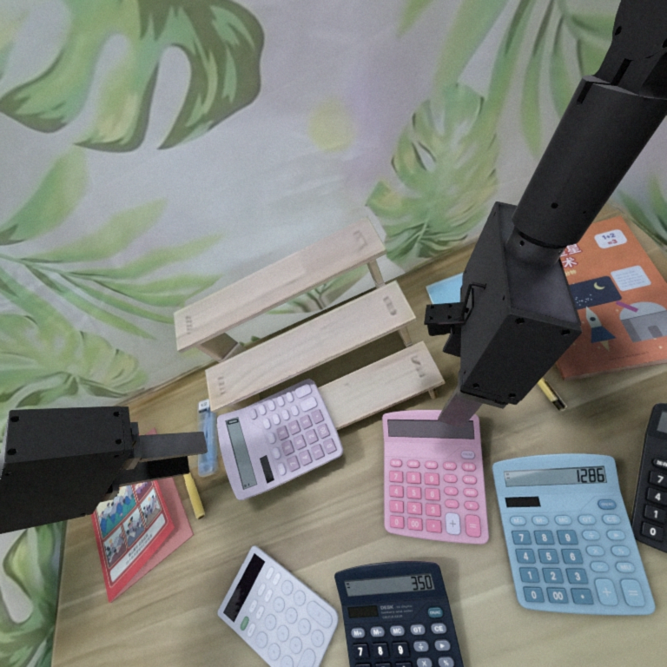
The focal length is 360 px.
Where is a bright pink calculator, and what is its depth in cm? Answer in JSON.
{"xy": [413, 472], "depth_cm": 44.1}
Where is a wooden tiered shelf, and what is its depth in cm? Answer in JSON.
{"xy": [338, 255], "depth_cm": 45.0}
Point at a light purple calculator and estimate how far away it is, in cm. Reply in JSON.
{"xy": [290, 451], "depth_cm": 46.0}
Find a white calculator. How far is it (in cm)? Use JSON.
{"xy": [283, 622], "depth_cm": 42.4}
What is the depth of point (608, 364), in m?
0.43
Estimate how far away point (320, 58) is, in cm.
32.1
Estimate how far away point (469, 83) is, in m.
0.38
